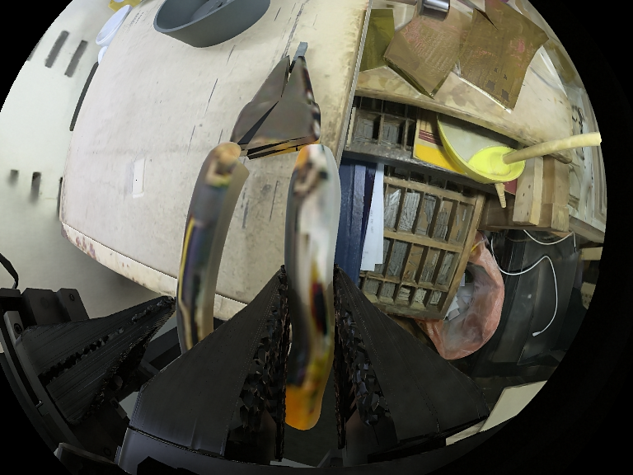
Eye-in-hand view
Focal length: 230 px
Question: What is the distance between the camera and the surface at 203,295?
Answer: Approx. 8.2 cm.

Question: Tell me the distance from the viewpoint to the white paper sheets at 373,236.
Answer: Approx. 42.7 cm.

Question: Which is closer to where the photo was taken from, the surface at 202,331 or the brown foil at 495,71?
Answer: The surface at 202,331.

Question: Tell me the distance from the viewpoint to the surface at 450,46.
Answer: Approx. 17.7 cm.

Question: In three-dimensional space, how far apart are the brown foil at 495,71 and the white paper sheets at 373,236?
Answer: Approx. 34.0 cm.

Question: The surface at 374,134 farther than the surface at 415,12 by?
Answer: Approx. 14.7 cm.

